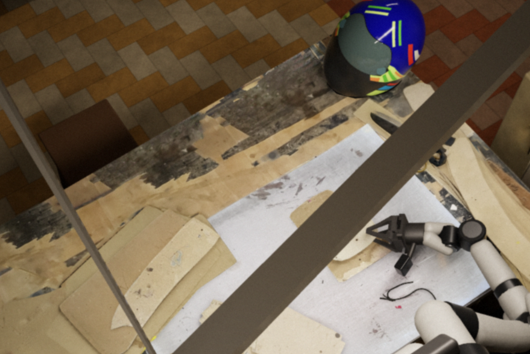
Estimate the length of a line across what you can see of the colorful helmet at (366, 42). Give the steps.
Actual size ≈ 24.4 cm
Edges: (335, 27), (413, 66)
Size in the image = sqrt((413 - 335)^2 + (66 - 27)^2) = 87 px
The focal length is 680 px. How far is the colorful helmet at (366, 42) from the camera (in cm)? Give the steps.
Depth = focal length * actual size / size in the image = 680 * 24.4 / 87 = 190.7 cm
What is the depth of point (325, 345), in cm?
167.7
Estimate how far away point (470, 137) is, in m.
1.949
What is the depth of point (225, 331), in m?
0.783
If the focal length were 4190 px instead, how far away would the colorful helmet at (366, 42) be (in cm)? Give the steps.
Depth = focal length * actual size / size in the image = 4190 * 24.4 / 87 = 1175.1 cm
